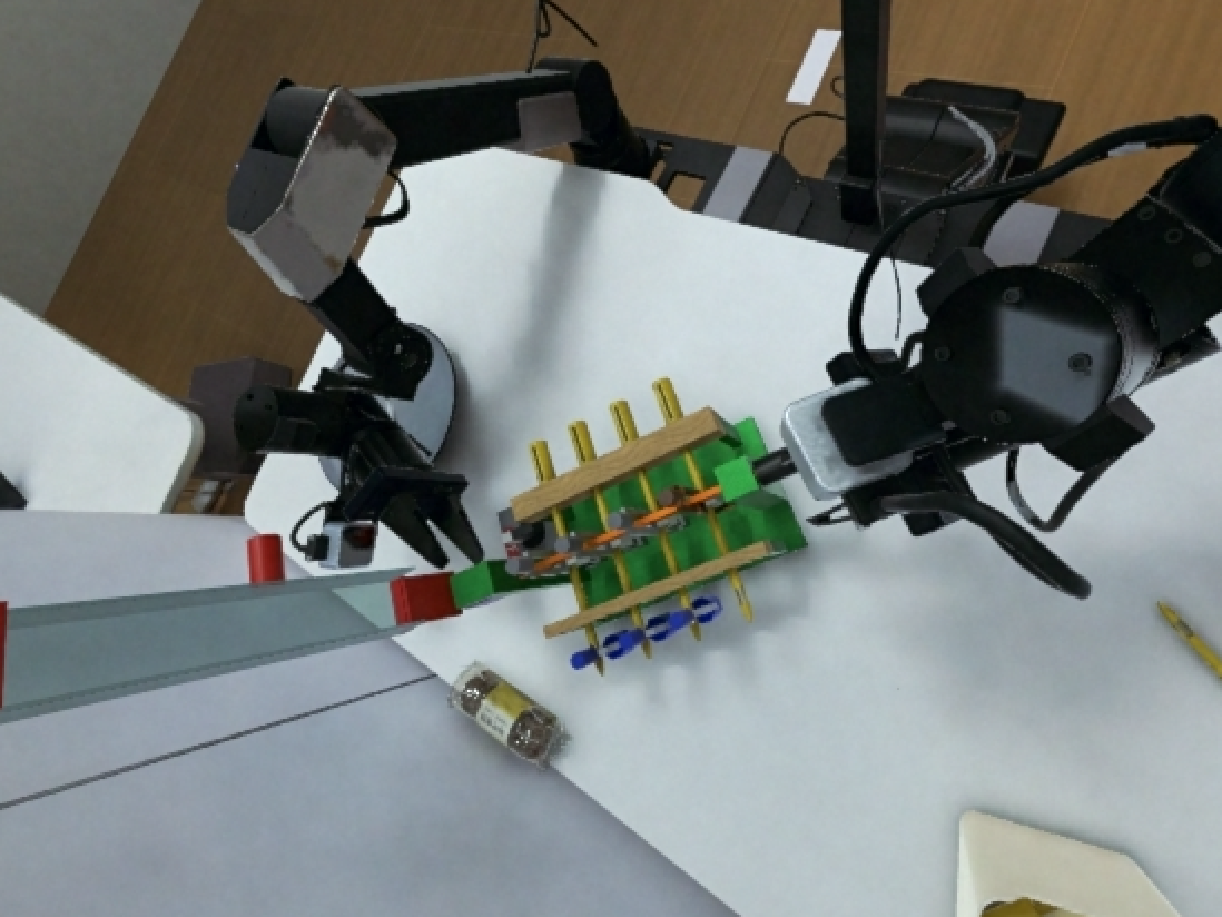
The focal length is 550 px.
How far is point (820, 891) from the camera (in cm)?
43.8
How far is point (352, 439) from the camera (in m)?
0.503
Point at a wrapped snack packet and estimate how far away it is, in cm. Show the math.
Position in the image: (495, 699)
Endpoints: (456, 676), (558, 753)
Size in pixels = √((558 − 456)² + (753 − 676)²) = 128 px
Real size ≈ 13.2 cm
Distance from the camera = focal length × real size / size in pixels = 550 × 13.2 / 128 = 56.7 cm
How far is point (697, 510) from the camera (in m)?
0.413
